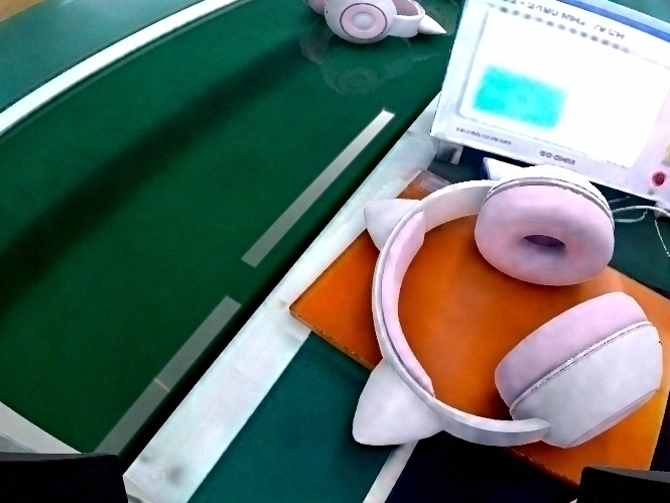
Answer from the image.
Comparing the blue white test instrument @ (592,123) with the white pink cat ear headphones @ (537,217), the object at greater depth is the blue white test instrument.
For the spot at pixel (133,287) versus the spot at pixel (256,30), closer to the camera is the spot at pixel (133,287).
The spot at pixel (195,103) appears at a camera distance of 46.7 cm.
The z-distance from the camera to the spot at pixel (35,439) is 12.5 cm.
